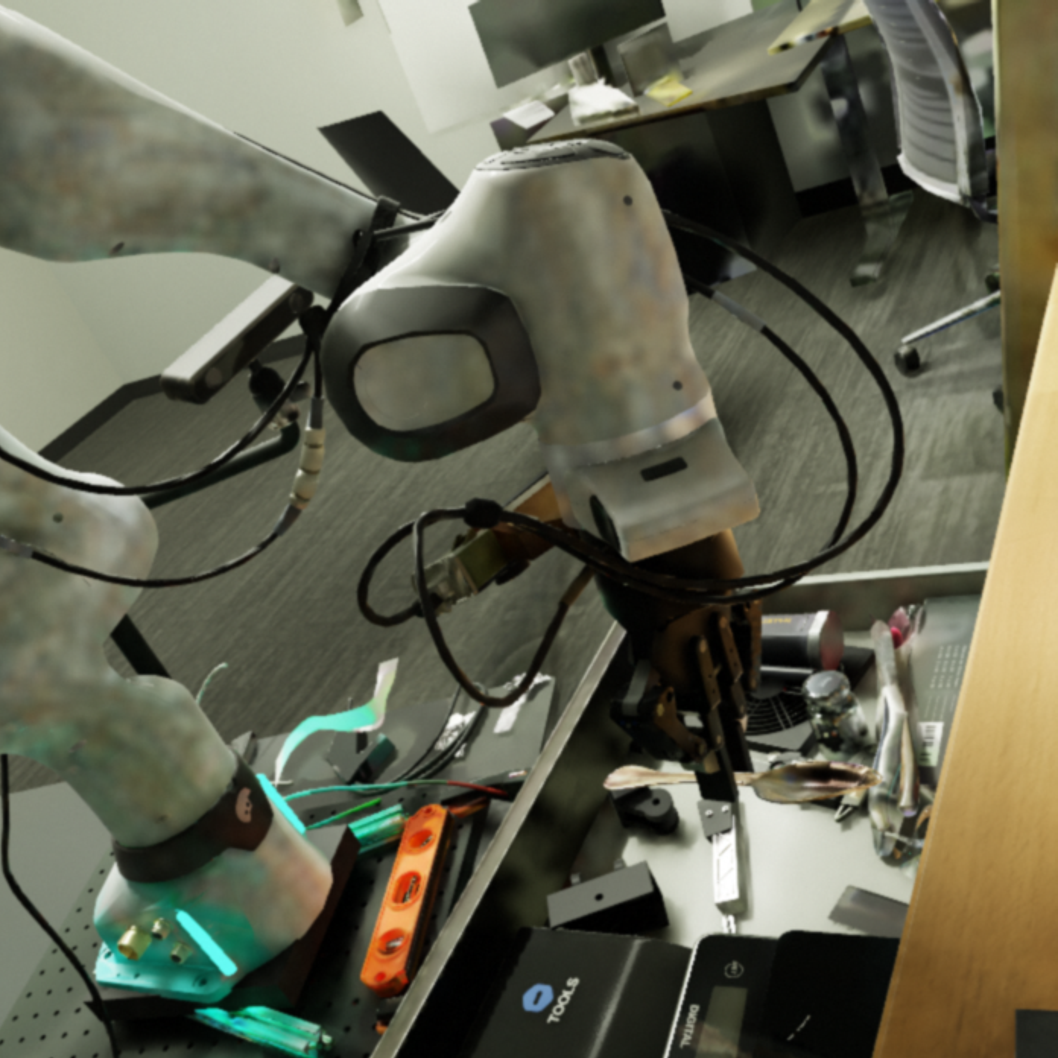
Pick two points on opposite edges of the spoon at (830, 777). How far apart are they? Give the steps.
True size ≈ 6.4 cm
Opposite edges: (754, 791), (874, 769)
Size in pixels = √((874 − 754)² + (791 − 769)²) = 122 px
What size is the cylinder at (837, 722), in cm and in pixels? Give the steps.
True size ≈ 6.7 cm
Opposite edges: (819, 672), (851, 758)
Size in pixels = √((851 − 819)² + (758 − 672)²) = 92 px
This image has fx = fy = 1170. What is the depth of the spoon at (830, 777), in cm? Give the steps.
Distance from the camera = focal length × true size / size in pixels = 1170 × 6.4 / 122 = 61.4 cm
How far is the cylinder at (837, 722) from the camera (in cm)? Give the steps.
Distance from the camera = focal length × true size / size in pixels = 1170 × 6.7 / 92 = 85.2 cm
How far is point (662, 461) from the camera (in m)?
0.538
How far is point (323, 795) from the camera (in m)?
1.192
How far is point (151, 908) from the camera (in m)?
0.919
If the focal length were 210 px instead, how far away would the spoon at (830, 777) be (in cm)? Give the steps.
Distance from the camera = focal length × true size / size in pixels = 210 × 6.4 / 122 = 11.0 cm
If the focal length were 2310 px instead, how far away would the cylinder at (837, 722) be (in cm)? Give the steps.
Distance from the camera = focal length × true size / size in pixels = 2310 × 6.7 / 92 = 168.2 cm
